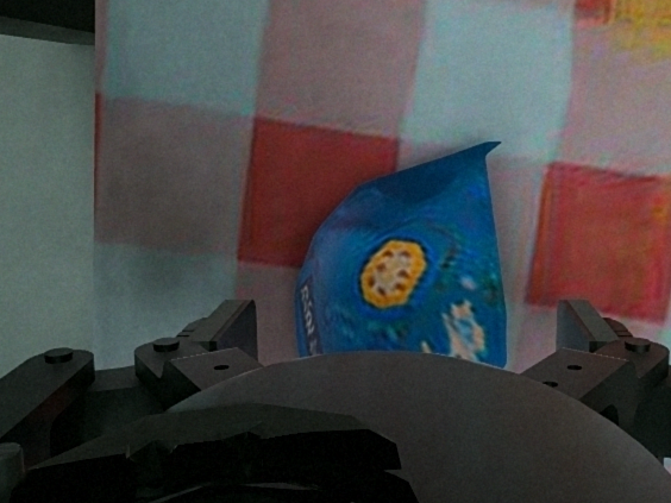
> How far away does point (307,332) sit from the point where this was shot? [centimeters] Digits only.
22.3
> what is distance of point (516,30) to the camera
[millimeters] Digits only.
209
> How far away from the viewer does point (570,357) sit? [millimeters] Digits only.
130
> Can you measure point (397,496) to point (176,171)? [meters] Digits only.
0.215
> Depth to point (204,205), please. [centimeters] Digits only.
22.8
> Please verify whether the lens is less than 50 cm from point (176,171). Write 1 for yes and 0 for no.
1
